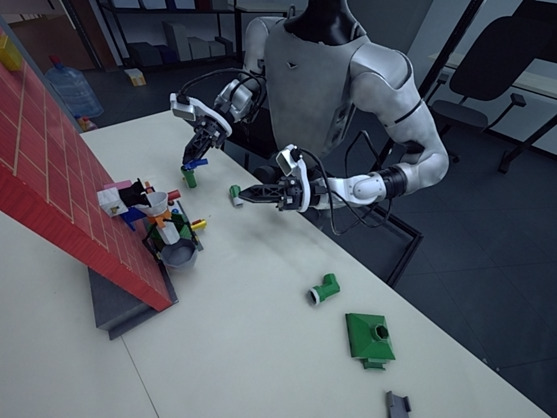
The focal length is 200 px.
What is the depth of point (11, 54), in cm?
16.2
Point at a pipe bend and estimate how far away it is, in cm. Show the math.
Location: (317, 292)
Edges: (308, 297), (337, 280)
Size in pixels = √((337 - 308)² + (297 - 280)²) = 34 px
Real size ≈ 6.4 cm
Distance = focal length × real size / size in pixels = 200 × 6.4 / 34 = 37.6 cm
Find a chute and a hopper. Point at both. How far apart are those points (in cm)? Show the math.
Chute: pixel (402, 404), depth ≈ 28.4 cm
Hopper: pixel (372, 357), depth ≈ 30.4 cm
Offset in the image plane ≈ 6.4 cm
Depth offset = 30.4 - 28.4 = 2.0 cm
Total distance = √(offset in the image plane² + depth offset²) = √(6.4² + 2.0²) = 6.7 cm
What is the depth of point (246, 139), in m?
1.208
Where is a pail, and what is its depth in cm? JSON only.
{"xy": [186, 254], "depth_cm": 34.4}
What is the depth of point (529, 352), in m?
1.051
